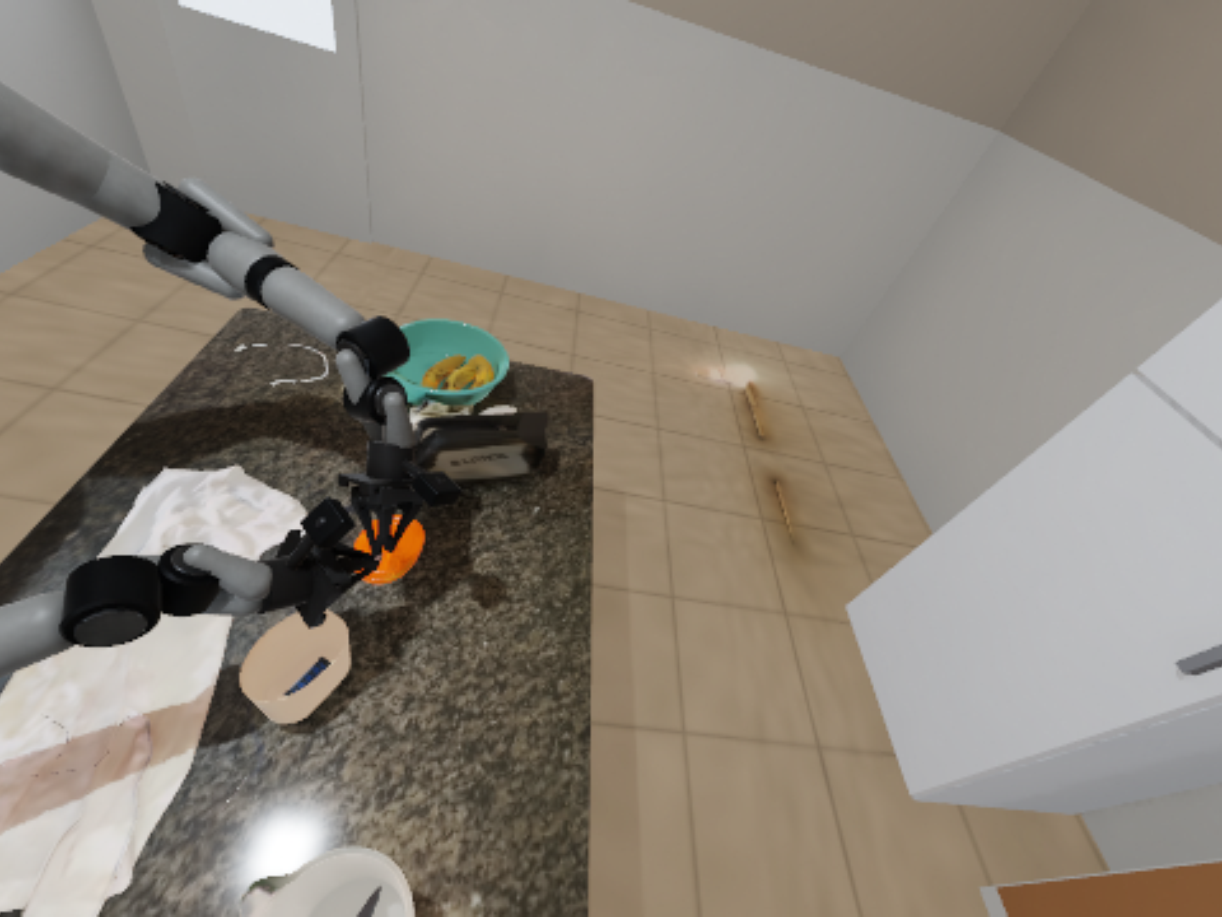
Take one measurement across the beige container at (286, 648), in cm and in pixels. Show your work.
True size ~ 11.0 cm
Edges: (268, 631), (329, 692)
Apparent size = sqrt((329 - 268)**2 + (692 - 631)**2) = 86 px
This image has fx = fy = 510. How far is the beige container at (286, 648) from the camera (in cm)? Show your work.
Distance from the camera = focal length * true size / apparent size = 510 * 11.0 / 86 = 65.2 cm
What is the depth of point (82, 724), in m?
0.60
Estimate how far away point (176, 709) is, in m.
0.63
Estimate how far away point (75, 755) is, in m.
0.58
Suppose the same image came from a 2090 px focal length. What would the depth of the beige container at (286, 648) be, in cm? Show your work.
Distance from the camera = focal length * true size / apparent size = 2090 * 11.0 / 86 = 267.3 cm
